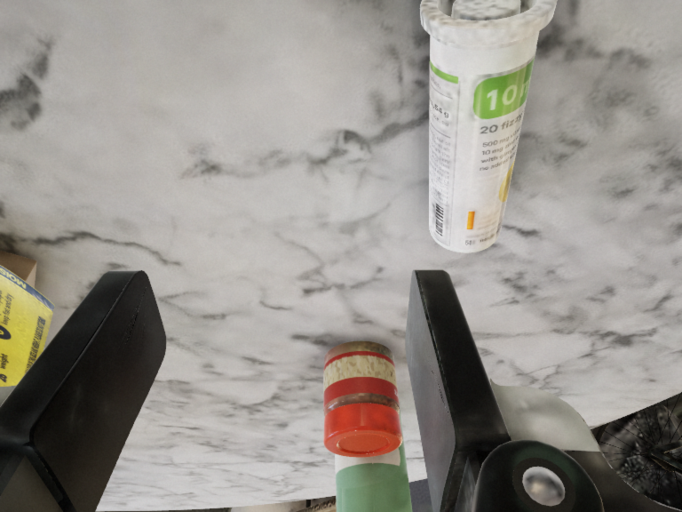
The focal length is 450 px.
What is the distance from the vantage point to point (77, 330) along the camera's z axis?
0.227 feet

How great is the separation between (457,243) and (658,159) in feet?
0.290

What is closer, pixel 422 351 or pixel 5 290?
pixel 422 351

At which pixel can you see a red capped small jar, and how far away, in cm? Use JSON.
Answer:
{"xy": [373, 376], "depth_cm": 25.3}

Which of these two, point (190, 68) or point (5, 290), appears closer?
point (190, 68)

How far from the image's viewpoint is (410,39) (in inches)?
5.51

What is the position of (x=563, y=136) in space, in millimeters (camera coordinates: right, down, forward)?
(84, -45, 167)

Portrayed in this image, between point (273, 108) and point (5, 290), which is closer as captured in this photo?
point (273, 108)

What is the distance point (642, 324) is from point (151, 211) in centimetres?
27.6

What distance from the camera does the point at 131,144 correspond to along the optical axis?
0.165 metres

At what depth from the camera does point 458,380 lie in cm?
6.1

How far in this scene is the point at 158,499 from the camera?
1.659ft

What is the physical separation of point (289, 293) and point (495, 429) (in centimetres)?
18.5

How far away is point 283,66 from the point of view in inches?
5.71

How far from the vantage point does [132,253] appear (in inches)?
8.19

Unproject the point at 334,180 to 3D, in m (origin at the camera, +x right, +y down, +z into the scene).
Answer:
(-0.003, -0.030, 0.180)

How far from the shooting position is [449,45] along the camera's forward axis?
4.54 inches

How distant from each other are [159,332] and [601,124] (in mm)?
165
